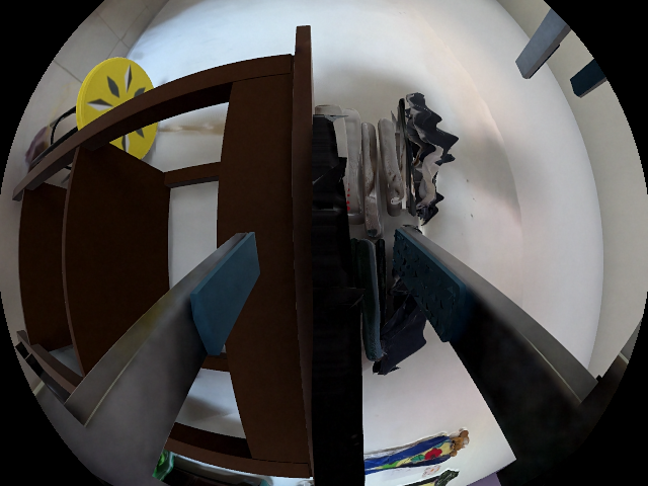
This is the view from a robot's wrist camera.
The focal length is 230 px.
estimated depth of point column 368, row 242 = 38 cm
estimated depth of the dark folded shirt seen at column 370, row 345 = 37 cm
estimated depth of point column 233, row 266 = 7 cm
